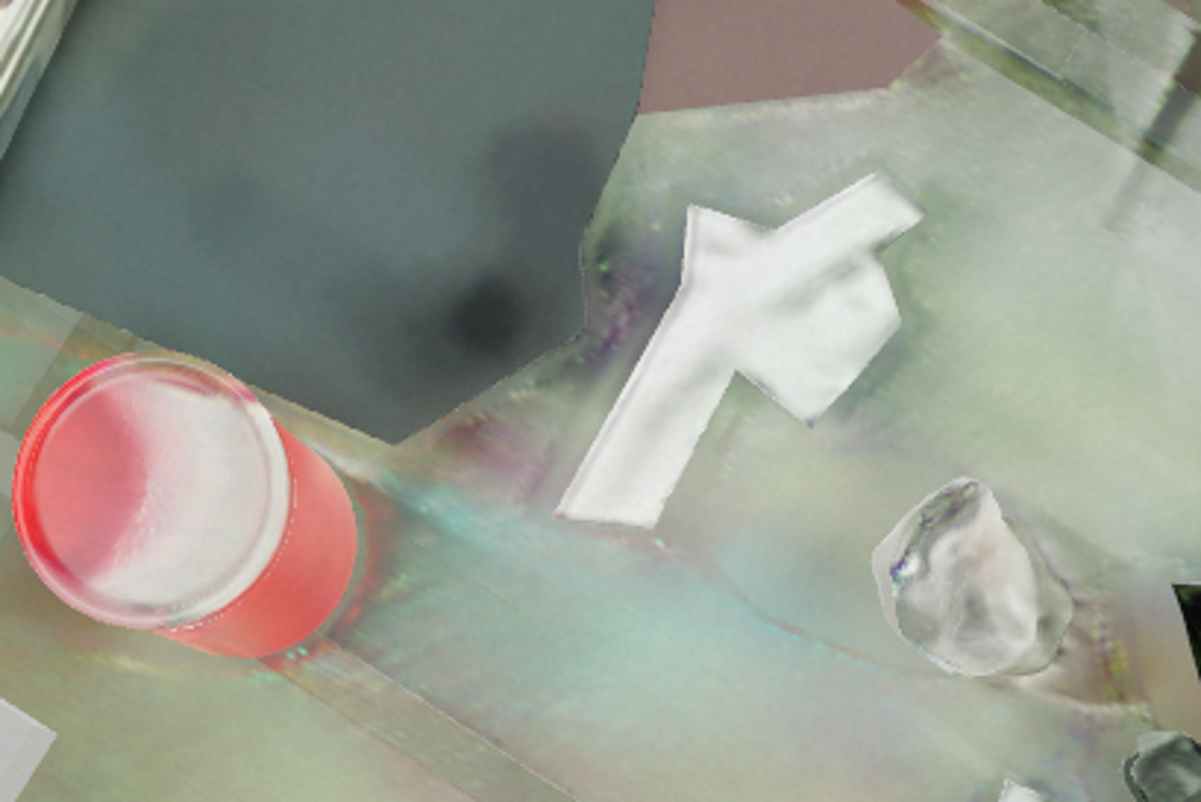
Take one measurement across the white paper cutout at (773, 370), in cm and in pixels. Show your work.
True size ≈ 11.4 cm
Edge pixels: (661, 320), (836, 398)
Size in the image = √((836 − 661)² + (398 − 320)²) = 192 px
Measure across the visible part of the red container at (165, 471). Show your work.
True size ≈ 14.8 cm
Edge pixels: (87, 613), (273, 419)
Size in the image = √((273 − 87)² + (613 − 419)²) = 269 px
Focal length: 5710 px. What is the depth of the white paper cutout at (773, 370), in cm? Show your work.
Distance from the camera = focal length × true size / size in the image = 5710 × 11.4 / 192 = 339.0 cm
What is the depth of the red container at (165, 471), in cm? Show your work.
Distance from the camera = focal length × true size / size in the image = 5710 × 14.8 / 269 = 314.2 cm
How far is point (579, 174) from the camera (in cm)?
335.3
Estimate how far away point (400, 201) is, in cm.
336.4
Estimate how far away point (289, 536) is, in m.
3.184
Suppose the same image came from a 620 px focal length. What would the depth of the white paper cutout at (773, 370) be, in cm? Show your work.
Distance from the camera = focal length × true size / size in the image = 620 × 11.4 / 192 = 36.8 cm
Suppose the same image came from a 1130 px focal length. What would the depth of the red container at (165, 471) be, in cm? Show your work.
Distance from the camera = focal length × true size / size in the image = 1130 × 14.8 / 269 = 62.2 cm
